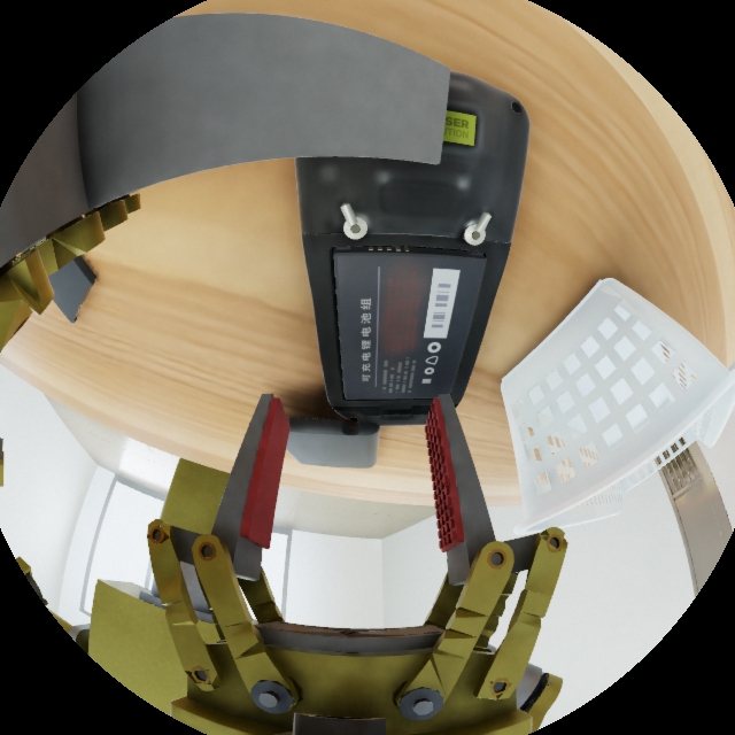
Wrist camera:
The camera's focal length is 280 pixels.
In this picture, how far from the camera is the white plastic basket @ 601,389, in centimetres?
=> ~8.7 cm
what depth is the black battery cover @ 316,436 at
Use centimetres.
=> ~14.2 cm
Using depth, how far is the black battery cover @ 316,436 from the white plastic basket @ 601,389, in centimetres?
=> ~14.0 cm
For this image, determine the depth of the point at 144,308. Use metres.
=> ~0.113 m
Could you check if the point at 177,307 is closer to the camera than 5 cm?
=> no
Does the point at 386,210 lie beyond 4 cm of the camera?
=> yes
